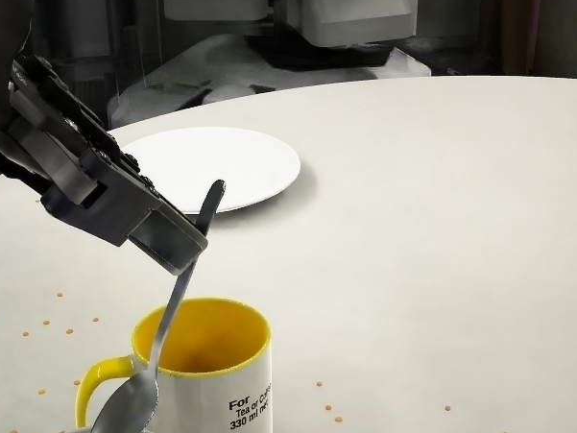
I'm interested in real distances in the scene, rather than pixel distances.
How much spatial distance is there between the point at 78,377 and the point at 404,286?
10.66 inches

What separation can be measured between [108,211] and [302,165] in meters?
0.68

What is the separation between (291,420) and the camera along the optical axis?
0.70 metres

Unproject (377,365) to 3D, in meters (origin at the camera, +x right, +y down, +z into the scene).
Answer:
(0.064, 0.107, 0.758)

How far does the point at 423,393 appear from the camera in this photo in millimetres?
728

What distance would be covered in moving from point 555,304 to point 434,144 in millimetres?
317

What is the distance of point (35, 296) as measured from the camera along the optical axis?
847 mm

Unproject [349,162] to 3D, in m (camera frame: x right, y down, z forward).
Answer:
(0.062, -0.054, 1.066)

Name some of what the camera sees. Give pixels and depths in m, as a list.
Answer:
- silver spoon [127,421]: 0.487 m

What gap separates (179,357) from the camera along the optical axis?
0.67 metres

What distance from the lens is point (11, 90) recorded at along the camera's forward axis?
0.37 m

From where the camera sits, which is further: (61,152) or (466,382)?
(466,382)

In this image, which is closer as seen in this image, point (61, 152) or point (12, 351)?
point (61, 152)

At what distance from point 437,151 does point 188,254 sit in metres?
0.67

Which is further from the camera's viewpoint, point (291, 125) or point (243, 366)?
point (291, 125)

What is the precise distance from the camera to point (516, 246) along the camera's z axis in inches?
35.82

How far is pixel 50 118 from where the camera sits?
375 mm

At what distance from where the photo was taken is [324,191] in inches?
39.71
